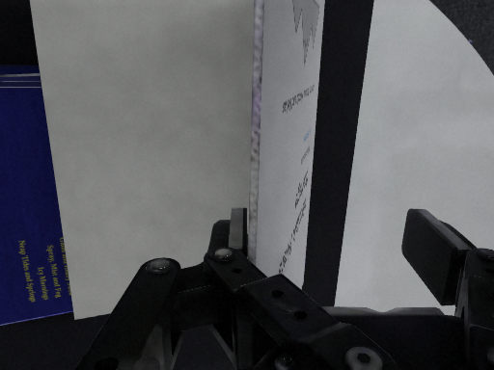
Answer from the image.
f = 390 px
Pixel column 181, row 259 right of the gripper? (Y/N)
N
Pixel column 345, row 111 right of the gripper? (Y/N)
Y
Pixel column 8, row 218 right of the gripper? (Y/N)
N
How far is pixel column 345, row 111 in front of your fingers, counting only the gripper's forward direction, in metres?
0.224 m forward.
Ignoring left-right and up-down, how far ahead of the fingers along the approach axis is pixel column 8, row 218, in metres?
Roughly 0.093 m.
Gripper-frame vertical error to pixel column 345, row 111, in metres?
0.015 m up.
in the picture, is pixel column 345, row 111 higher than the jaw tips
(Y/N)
Y.
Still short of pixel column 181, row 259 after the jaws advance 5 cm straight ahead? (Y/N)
Y
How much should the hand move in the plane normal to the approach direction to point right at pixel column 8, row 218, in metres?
0.201 m left, 0.040 m down.
